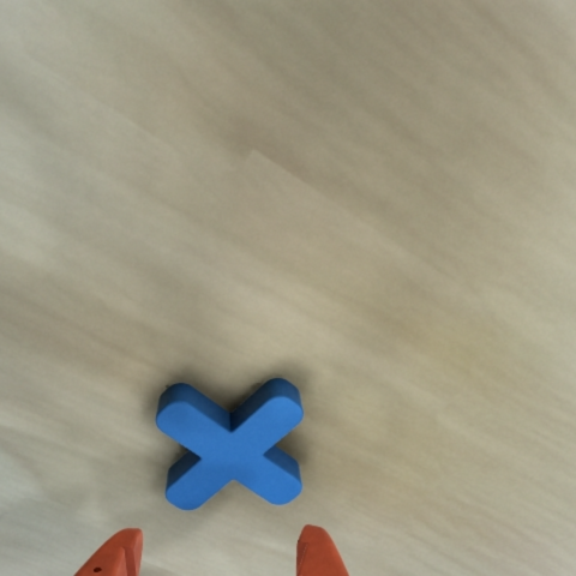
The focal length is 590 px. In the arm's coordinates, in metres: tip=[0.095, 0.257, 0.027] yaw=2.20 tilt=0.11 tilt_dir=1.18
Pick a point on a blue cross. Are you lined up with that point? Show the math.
Blue cross: at (213, 442)
Spot straight below the gripper: (212, 461)
Gap right in the picture: about 0.000 m
Gap up in the picture: about 0.007 m
Picture right, in the arm's axes = (cos(yaw), sin(yaw)) = (cos(2.20), sin(2.20)) = (-0.589, 0.808)
Picture up, in the arm's axes = (-sin(yaw), cos(yaw)) = (-0.808, -0.589)
Move = gap right * picture right + gap up * picture up = 0.000 * (-0.589, 0.808) + 0.007 * (-0.808, -0.589) = (-0.006, -0.004) m
Goal = tip + move = (0.095, 0.257) + (-0.006, -0.004) = (0.089, 0.253) m
Distance to move = sqrt((-0.006)^2 + (-0.004)^2) = 0.007 m
Lined up (within 0.02 m)? 0.007 < 0.02, so yes
